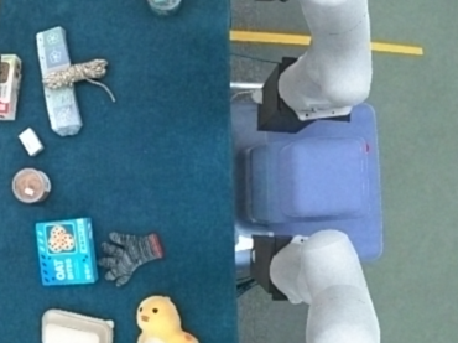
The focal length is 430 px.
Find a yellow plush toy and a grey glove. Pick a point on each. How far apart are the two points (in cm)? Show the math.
Yellow plush toy: at (161, 342), depth: about 92.2 cm
Grey glove: at (142, 245), depth: about 104.7 cm
Gap across the image: about 21.9 cm
Depth gap = 104.7 - 92.2 = 12.5 cm
Total distance = sqrt(gap across the image^2 + depth gap^2) = sqrt(21.9^2 + 12.5^2) = 25.2 cm
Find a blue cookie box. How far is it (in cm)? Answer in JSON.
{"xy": [74, 245], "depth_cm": 97.9}
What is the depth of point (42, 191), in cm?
98.3
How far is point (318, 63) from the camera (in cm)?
82.9
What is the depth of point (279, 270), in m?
1.040
